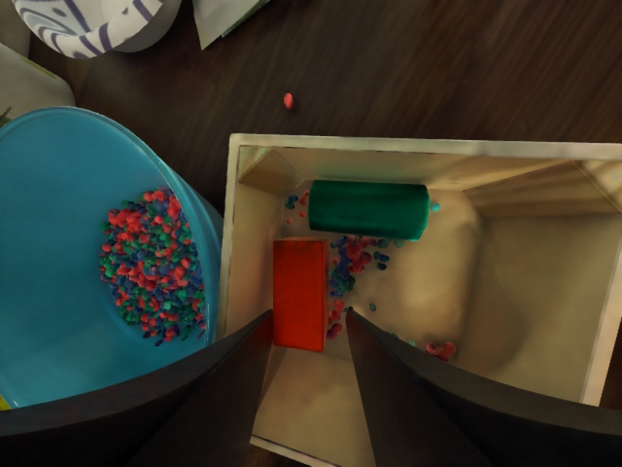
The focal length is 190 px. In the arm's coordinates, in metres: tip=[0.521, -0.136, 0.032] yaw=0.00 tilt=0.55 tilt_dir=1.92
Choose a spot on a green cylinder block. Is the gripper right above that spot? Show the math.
Green cylinder block: pixel (337, 202)
Spot straight below the gripper: (316, 301)
Gap right in the image ~ 0.016 m
Gap up in the image ~ 0.065 m
Image right, in the arm's axes = (cos(yaw), sin(yaw)) = (cos(0.00), sin(0.00)) = (1.000, 0.000)
Image up, in the arm's axes = (-sin(yaw), cos(yaw)) = (0.000, 1.000)
Move = gap right * image right + gap up * image up = 0.016 * (1.000, 0.000) + 0.065 * (0.000, 1.000) = (0.016, 0.065) m
Goal = tip + move = (0.521, -0.136) + (0.016, 0.065) = (0.537, -0.071) m
Length of the move = sqrt(0.016**2 + 0.065**2) = 0.067 m
Lined up (within 0.02 m)? 0.067 >= 0.02, so no
